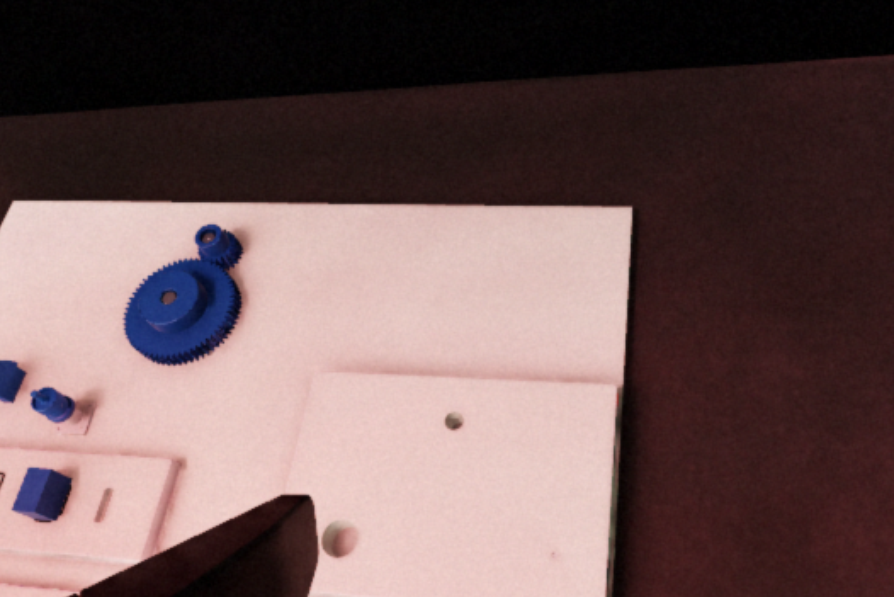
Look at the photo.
Looking down the gripper's axis, the fingertips are behind the small blue block at [7, 375] by 28.5 cm.
Aligning the claw with the spot at [886, 591] in the tool frame takes 13.3 cm right and 13.9 cm down.
Along the gripper's pointing direction, the spot at [609, 177] lies ahead of the fingertips by 36.0 cm.
To bring the jaws onto the spot at [609, 177] vertically in the wrist view, the gripper should travel 1.8 cm up.
The side offset from the fingertips to the small blue block at [7, 375] works out to 29.6 cm left.
Projected onto the approach axis, the distance from the fingertips to the spot at [886, 591] comes to 19.6 cm.
